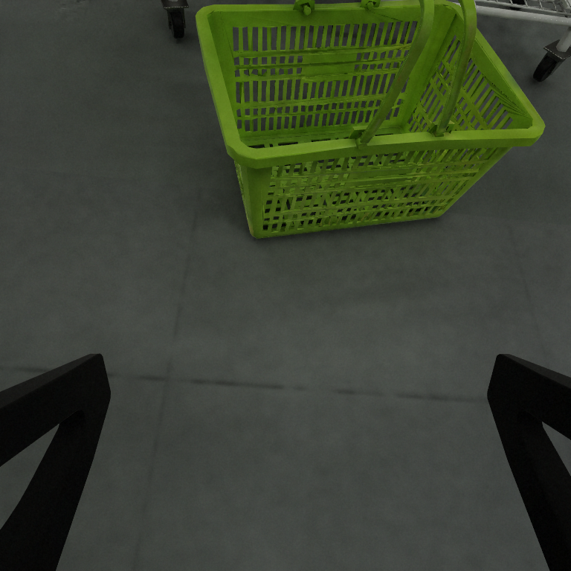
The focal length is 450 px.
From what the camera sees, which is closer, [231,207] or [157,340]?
[157,340]

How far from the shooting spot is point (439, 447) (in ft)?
1.584

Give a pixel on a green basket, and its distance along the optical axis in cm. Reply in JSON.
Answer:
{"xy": [425, 64], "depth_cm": 64.6}

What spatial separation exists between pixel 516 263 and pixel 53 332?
0.597 m

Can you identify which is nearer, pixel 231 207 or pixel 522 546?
pixel 522 546

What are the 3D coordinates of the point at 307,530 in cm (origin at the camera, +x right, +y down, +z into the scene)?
(2.1, 23.4, 42.9)

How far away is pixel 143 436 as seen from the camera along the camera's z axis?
1.492 feet

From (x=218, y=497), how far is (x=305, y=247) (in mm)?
315

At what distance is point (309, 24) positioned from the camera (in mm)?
562

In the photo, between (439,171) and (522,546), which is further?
(439,171)

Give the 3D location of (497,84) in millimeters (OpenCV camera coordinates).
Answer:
(251, -239, 533)

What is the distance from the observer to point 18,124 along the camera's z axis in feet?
2.123

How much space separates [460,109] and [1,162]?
0.622 metres

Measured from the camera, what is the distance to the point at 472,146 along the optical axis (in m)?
0.469

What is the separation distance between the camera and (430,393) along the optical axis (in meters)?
0.513

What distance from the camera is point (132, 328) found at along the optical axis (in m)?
0.512

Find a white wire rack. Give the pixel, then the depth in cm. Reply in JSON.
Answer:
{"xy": [556, 56], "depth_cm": 79.5}

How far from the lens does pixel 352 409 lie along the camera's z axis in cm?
49.3

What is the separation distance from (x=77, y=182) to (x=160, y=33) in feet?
1.186
